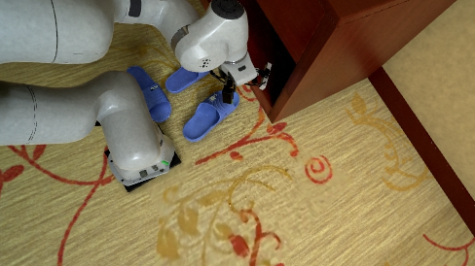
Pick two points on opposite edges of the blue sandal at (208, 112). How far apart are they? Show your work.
True size ≈ 10.6 cm
Opposite edges: (200, 103), (218, 123)
Size in the image = √((218 - 200)² + (123 - 103)²) = 27 px
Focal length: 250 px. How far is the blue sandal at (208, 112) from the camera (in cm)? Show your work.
Depth = focal length × true size / size in the image = 250 × 10.6 / 27 = 98.1 cm
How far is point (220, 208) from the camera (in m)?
0.939
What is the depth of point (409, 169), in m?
1.168
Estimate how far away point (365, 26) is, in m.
0.602
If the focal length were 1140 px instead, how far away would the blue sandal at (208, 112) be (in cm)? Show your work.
Depth = focal length × true size / size in the image = 1140 × 10.6 / 27 = 447.6 cm
